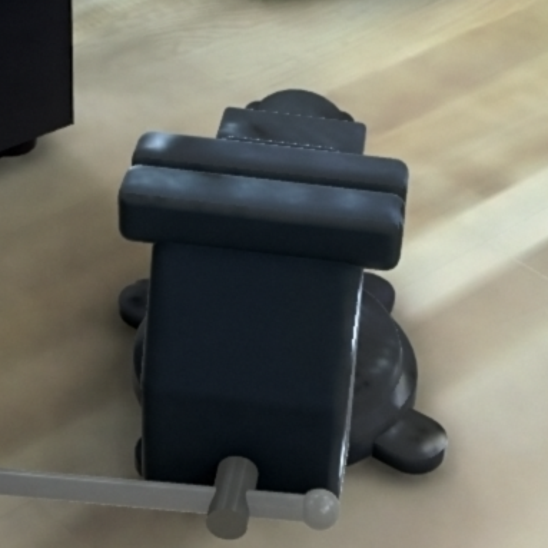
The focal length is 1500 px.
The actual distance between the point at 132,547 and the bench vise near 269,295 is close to 13 centimeters.
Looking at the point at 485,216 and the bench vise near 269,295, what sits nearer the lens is the bench vise near 269,295.
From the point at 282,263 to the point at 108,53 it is 41 centimeters.
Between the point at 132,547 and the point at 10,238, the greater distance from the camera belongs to the point at 10,238.
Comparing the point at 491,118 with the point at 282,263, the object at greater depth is the point at 491,118.
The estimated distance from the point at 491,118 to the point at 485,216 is 10 centimeters.
